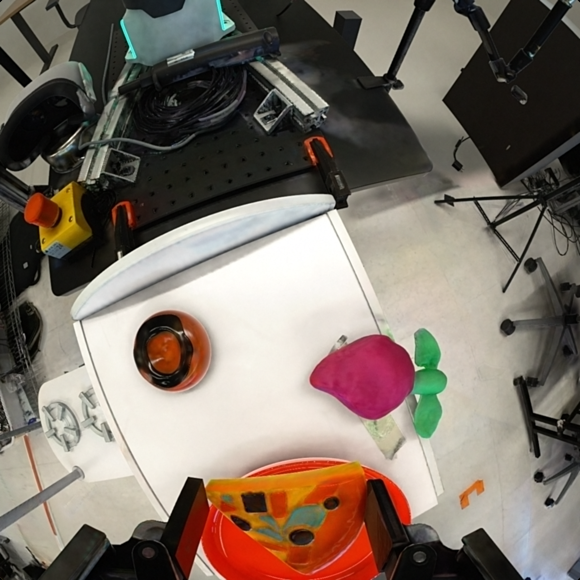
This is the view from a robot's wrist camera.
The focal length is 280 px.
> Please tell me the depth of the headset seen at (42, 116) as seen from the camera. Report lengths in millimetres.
259 millimetres
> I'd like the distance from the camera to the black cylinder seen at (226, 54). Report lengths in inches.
11.4 inches
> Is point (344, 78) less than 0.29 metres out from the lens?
nope
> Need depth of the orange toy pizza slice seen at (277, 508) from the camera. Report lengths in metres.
0.091 metres
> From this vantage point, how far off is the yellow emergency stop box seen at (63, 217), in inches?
10.4 inches
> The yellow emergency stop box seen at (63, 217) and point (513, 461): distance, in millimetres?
1930 millimetres
